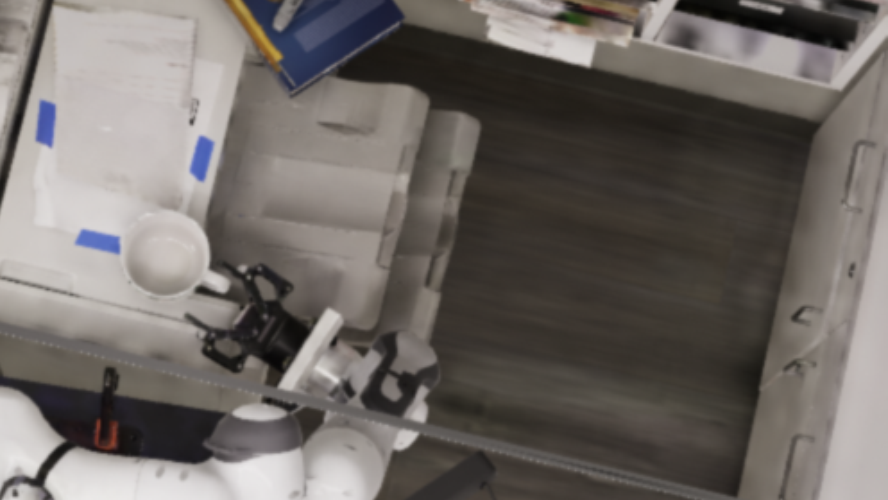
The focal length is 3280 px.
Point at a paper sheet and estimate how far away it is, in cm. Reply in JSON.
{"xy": [149, 85], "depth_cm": 451.4}
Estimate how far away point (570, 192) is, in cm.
553.9
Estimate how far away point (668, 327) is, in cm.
550.6
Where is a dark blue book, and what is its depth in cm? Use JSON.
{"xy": [307, 49], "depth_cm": 448.7}
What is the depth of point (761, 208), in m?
5.55
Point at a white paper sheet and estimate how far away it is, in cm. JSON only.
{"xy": [63, 194], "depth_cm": 448.5}
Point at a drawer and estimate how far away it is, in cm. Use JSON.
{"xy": [804, 499], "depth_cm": 470.6}
